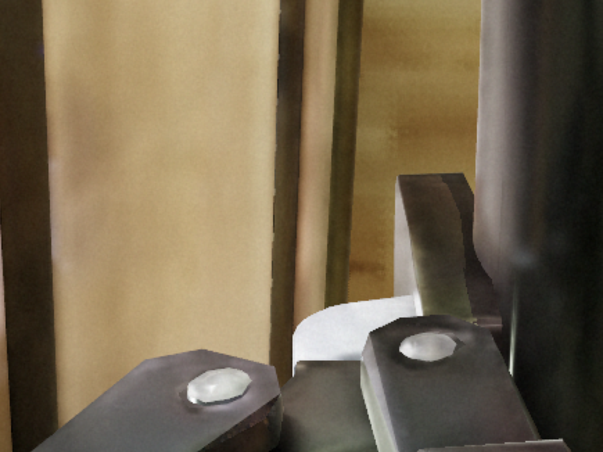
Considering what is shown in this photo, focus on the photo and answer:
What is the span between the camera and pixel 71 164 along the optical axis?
146mm

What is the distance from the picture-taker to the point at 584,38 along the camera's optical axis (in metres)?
0.13

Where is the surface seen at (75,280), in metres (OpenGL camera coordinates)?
(-0.022, -0.006, -0.150)

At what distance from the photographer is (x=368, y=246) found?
22.5cm

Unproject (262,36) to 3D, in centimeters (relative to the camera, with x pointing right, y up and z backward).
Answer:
(-0.5, 2.2, -17.9)

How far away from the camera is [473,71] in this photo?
0.26 meters

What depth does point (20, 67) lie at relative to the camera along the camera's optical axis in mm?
135

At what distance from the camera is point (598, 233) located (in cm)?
13.2

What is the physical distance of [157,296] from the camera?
0.548 feet

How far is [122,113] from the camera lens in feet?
0.50

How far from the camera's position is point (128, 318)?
16.2 centimetres
